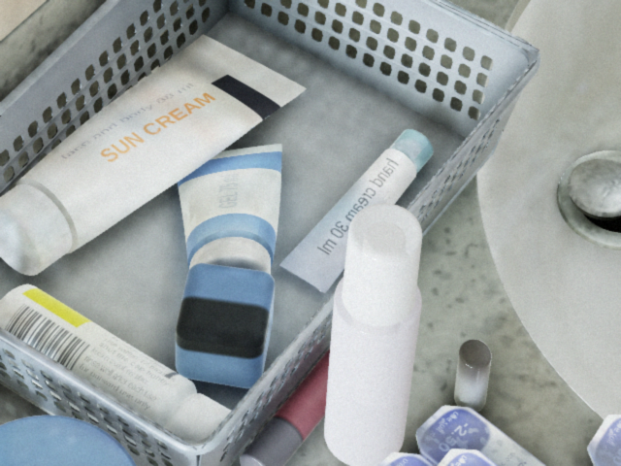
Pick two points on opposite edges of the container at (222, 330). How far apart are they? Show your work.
True span ≈ 4.4 cm
Edge pixels: (214, 383), (233, 267)
Span in pixels = √((233 − 214)² + (383 − 267)²) = 118 px
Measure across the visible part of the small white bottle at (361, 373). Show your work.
True span ≈ 2.9 cm
Edge pixels: (329, 369), (411, 379)
Span in pixels = √((411 − 329)² + (379 − 369)²) = 83 px
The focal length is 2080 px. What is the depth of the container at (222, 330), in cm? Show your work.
Distance = focal length × true span ÷ span in pixels = 2080 × 4.4 ÷ 118 = 77.6 cm
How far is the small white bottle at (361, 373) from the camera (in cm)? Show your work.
Distance = focal length × true span ÷ span in pixels = 2080 × 2.9 ÷ 83 = 72.7 cm
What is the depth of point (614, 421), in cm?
76.1
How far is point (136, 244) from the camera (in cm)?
81.7
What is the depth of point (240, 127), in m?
0.84
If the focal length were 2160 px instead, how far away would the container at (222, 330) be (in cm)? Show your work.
Distance = focal length × true span ÷ span in pixels = 2160 × 4.4 ÷ 118 = 80.5 cm
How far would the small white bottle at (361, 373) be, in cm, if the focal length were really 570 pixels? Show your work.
Distance = focal length × true span ÷ span in pixels = 570 × 2.9 ÷ 83 = 19.9 cm
